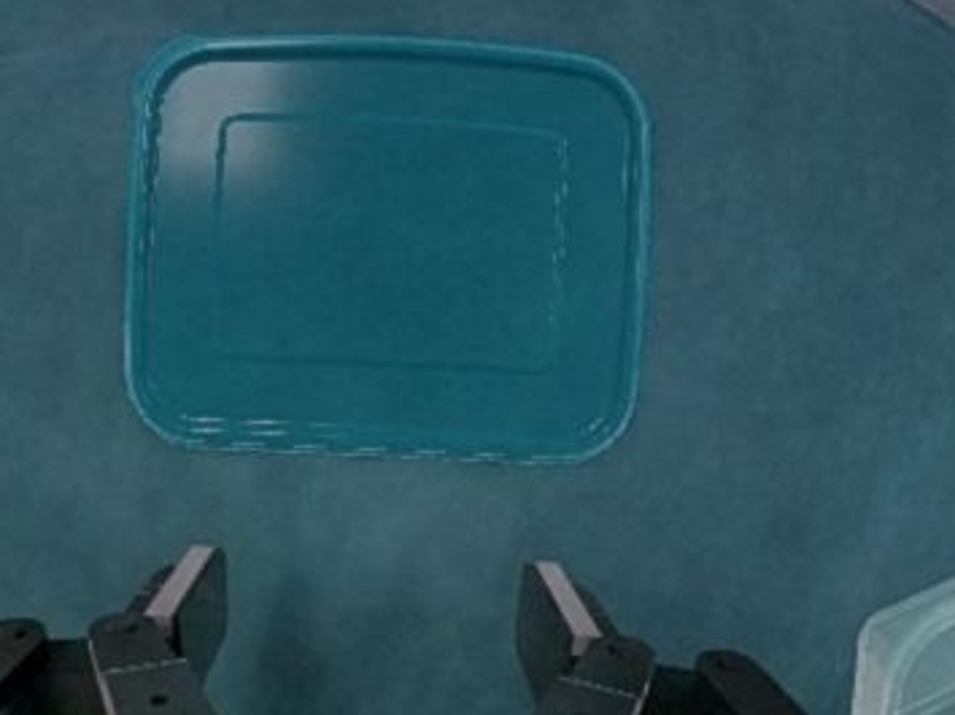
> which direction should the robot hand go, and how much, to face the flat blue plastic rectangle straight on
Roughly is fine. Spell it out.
Left by zero centimetres / up by seven centimetres.
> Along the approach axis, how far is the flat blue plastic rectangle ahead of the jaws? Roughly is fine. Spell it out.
Four centimetres.
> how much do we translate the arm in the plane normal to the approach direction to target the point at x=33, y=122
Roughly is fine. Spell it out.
Left by ten centimetres / up by twelve centimetres.
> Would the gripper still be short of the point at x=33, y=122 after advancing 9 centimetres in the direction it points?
Nope.
